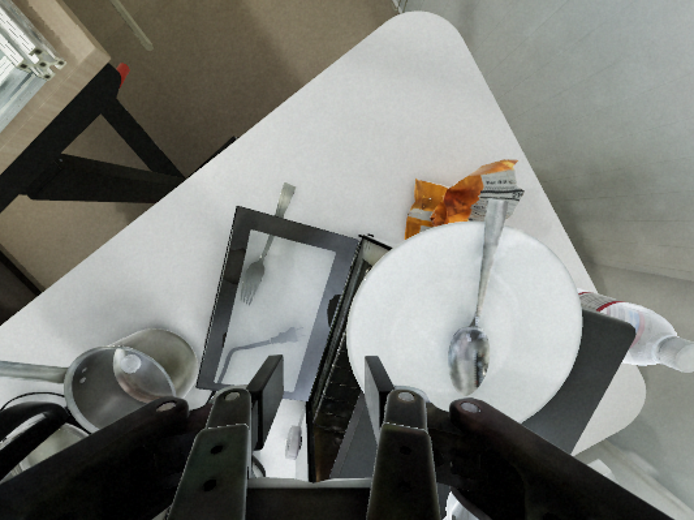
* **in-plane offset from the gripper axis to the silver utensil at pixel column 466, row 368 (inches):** 4 right, 1 down
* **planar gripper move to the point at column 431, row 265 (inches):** 3 right, 2 up
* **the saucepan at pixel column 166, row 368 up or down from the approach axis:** down
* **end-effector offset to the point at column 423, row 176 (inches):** 6 right, 7 up, 10 forward
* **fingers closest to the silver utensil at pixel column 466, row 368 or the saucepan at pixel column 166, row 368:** silver utensil
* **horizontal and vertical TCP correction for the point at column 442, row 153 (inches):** 7 right, 9 up
